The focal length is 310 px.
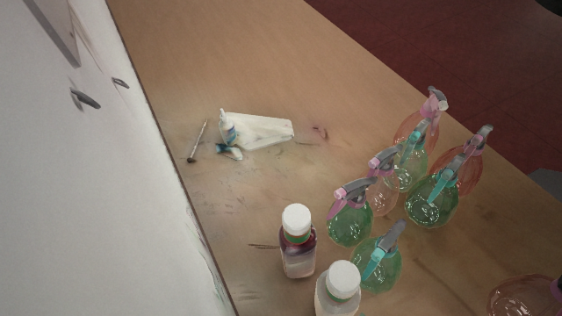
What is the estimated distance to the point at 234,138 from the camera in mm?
747

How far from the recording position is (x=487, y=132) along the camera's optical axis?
0.508 meters

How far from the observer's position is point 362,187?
0.477 meters

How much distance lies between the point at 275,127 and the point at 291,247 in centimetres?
38.4

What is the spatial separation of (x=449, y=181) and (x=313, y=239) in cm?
25.3

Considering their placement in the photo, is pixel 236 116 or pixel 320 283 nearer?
pixel 320 283

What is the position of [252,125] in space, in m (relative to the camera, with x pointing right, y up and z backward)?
(-0.073, 0.084, -0.784)

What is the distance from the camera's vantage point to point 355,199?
1.626 feet

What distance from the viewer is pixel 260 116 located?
2.637ft

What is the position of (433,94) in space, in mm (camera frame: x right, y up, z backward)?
(288, 120, -582)

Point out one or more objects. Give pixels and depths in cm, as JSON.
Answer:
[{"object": "off-white flat slab", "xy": [252, 136], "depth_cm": 76.2}, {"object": "green spray bottle", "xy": [434, 201], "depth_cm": 54.3}]

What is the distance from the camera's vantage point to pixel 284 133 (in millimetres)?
761

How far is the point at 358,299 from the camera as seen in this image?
41.3 centimetres

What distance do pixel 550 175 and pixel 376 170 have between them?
1171 mm

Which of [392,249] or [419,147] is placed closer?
[392,249]

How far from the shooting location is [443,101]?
54.0 centimetres

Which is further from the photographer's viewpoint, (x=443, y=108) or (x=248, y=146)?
(x=248, y=146)

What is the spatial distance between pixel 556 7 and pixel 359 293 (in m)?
0.443
